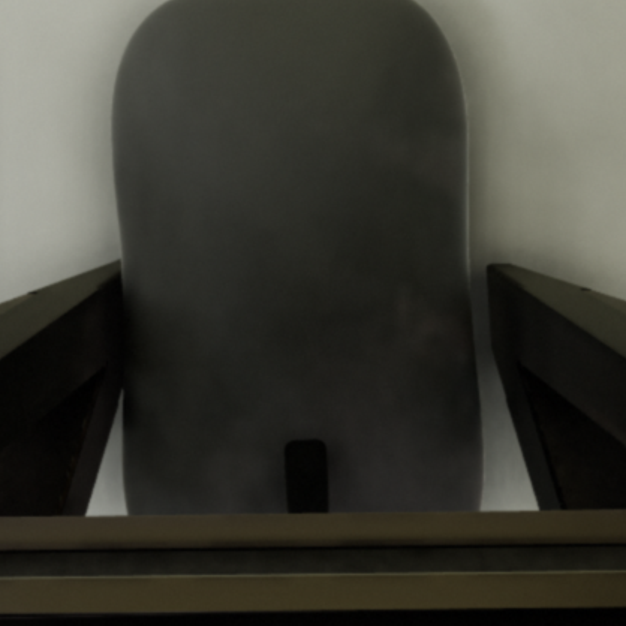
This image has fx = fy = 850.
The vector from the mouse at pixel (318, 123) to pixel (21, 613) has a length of 82 mm.
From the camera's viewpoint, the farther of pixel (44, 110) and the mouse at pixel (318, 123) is pixel (44, 110).
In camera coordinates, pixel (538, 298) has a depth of 140 mm.
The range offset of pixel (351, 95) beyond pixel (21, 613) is 55 mm.
